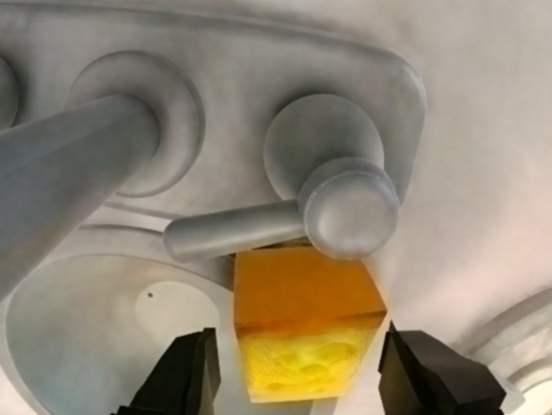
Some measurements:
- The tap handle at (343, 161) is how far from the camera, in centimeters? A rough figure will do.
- 6 centimeters
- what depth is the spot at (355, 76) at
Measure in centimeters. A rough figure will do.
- 9 centimeters
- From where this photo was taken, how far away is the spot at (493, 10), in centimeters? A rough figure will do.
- 10 centimeters
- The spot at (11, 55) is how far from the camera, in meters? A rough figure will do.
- 0.09 meters
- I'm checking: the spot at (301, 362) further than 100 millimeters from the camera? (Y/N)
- Y
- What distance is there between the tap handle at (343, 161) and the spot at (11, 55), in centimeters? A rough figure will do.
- 10 centimeters
